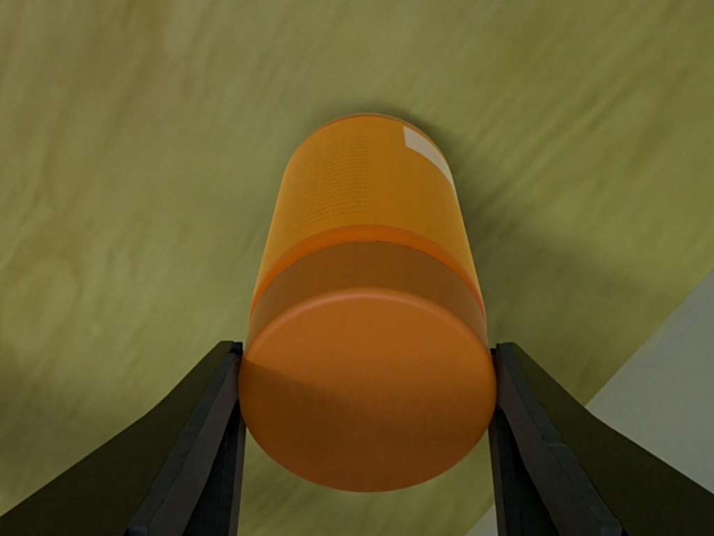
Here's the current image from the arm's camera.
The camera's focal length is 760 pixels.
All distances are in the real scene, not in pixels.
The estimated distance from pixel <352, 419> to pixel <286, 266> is three centimetres.
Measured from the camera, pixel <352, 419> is fifteen centimetres away.
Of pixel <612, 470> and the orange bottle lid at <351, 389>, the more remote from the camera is the orange bottle lid at <351, 389>.
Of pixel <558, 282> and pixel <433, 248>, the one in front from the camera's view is pixel <433, 248>.
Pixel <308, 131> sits twenty-six centimetres from the camera.
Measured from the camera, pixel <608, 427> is eleven centimetres away.
